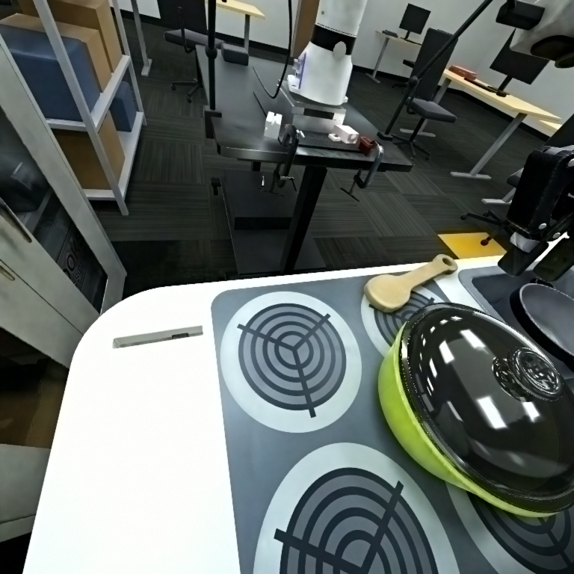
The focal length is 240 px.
Query: How far is the black lid at (461, 354) to the spot at (293, 195) in cm? Number only.
Result: 145.9
Query: Is the gap between the camera and the wooden utensil at (398, 287) smaller than 20 cm? True or false?
Result: false
Query: Which of the spot at (106, 563) and the spot at (246, 56) is at the front, depth-wise?
Result: spot at (106, 563)
Query: I want to know how far the spot at (255, 472) is from the camera. [cm] Number only.
Result: 14.3
Query: Give the depth of the black lid at (461, 354) relative to the camera. [cm] Number only.
Result: 14.1
